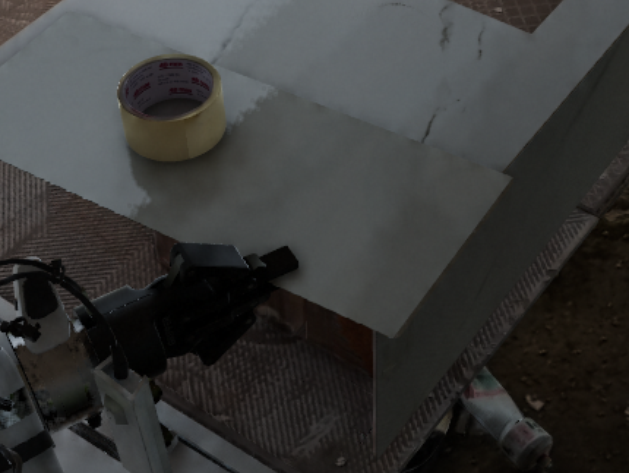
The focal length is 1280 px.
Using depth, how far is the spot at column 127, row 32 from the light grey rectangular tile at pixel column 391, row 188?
About 34 centimetres, straight-line.
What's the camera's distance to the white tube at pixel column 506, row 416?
232 centimetres from the camera.
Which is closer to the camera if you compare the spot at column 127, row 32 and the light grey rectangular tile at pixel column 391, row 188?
It looks like the light grey rectangular tile at pixel column 391, row 188 is nearer.
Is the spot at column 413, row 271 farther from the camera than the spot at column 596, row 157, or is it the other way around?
The spot at column 596, row 157.
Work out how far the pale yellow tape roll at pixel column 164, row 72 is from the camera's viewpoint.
115 centimetres or so.
